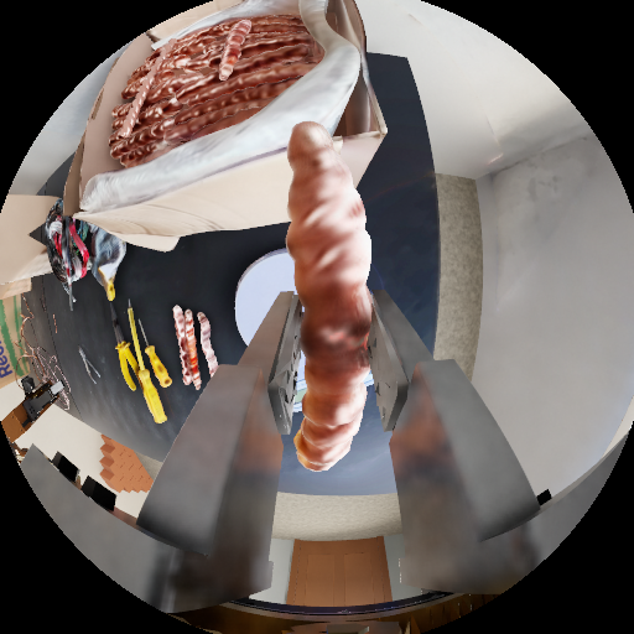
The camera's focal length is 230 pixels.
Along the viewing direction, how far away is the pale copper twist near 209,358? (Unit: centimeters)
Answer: It's about 30.9 centimeters away.
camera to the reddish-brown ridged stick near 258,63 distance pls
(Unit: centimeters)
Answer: It's about 9.5 centimeters away.
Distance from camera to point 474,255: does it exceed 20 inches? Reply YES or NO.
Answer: YES.
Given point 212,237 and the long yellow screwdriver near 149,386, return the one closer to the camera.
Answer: Point 212,237 is closest.
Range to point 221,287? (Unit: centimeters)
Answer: I'd say 29.7 centimeters.
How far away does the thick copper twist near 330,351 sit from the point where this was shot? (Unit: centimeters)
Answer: Maybe 5.7 centimeters.
